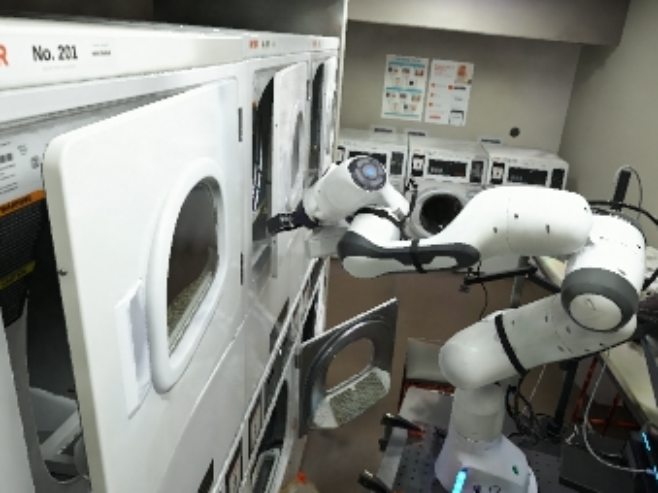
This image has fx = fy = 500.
the dryer door at (173,276) distance from lens (meters): 0.66
point (352,389) depth value (meters): 2.25
distance between point (323,408) and the dryer door at (173,276) (meters): 1.61
point (323,408) depth estimate (meters): 2.13
3D dist point (488,193) to point (427,361) (meters): 1.84
point (427,361) distance from lens (meters): 2.48
point (309,414) behind point (488,193) (depth) (meters): 1.32
